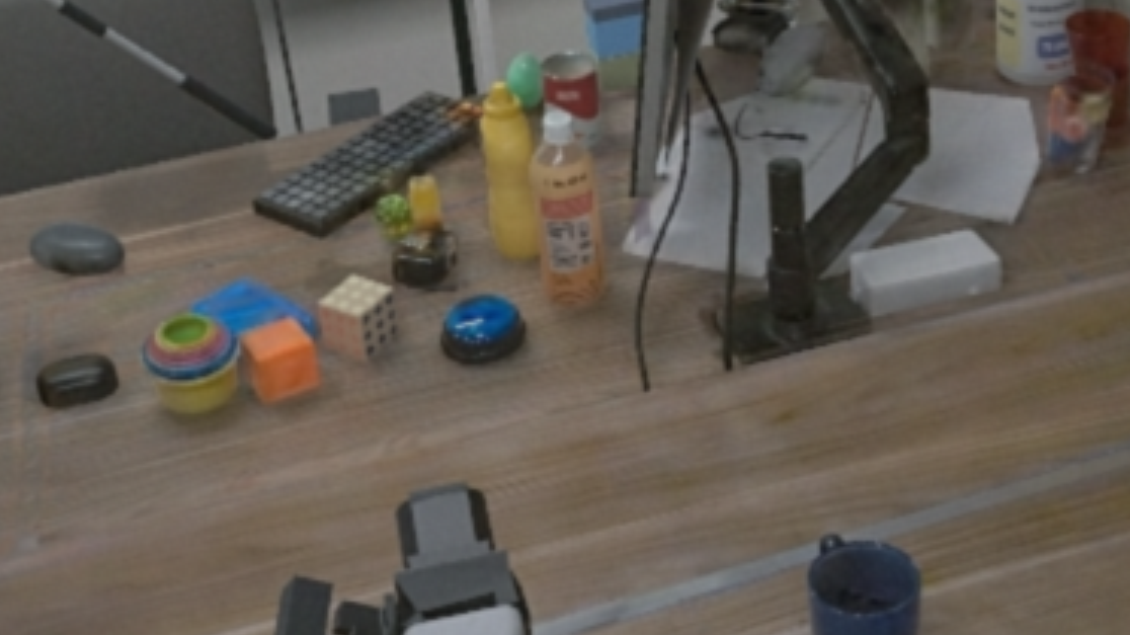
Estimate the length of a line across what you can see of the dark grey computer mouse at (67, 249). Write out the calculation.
Physical span ~ 10.4 cm
Endpoints: (30, 249), (124, 249)
Span in the image = 124 - 30 = 94 px
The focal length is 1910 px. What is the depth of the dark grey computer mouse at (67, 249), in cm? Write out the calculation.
Distance from the camera = focal length * physical span / span in the image = 1910 * 10.4 / 94 = 211.3 cm
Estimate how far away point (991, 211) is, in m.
2.11
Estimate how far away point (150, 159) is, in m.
2.76
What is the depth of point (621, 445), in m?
1.73
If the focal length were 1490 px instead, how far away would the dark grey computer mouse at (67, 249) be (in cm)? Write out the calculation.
Distance from the camera = focal length * physical span / span in the image = 1490 * 10.4 / 94 = 164.9 cm
